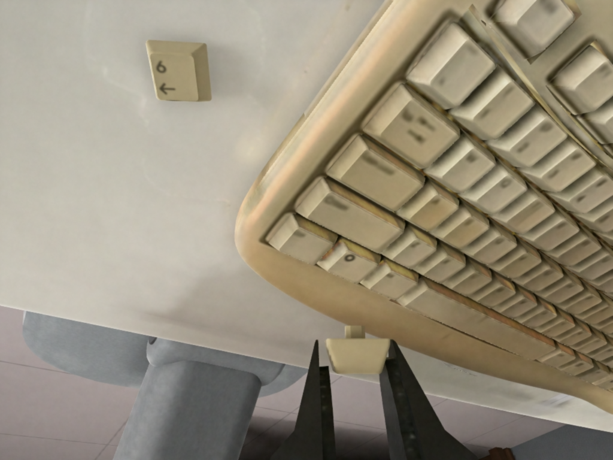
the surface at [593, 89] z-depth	0.10 meters
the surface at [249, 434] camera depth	1.70 meters
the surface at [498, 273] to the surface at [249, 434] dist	1.83 meters
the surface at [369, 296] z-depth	0.17 meters
